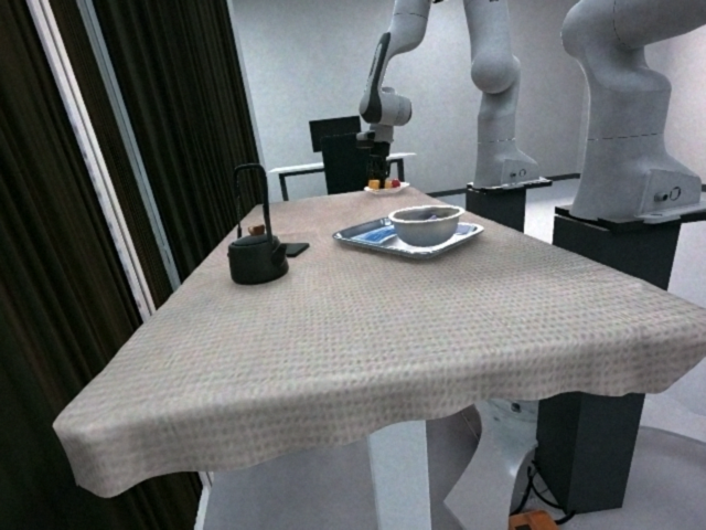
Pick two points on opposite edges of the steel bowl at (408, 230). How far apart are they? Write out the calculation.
True size ≈ 10.9 cm
Edge pixels: (394, 226), (457, 226)
Size in pixels = 457 − 394 = 63 px
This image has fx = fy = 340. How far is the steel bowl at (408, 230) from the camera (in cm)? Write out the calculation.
Distance = focal length × true size ÷ size in pixels = 340 × 10.9 ÷ 63 = 58.8 cm
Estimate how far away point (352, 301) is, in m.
0.436
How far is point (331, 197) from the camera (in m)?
1.373
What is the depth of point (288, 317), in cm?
41.5
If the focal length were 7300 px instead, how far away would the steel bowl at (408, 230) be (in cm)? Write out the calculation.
Distance = focal length × true size ÷ size in pixels = 7300 × 10.9 ÷ 63 = 1263.0 cm
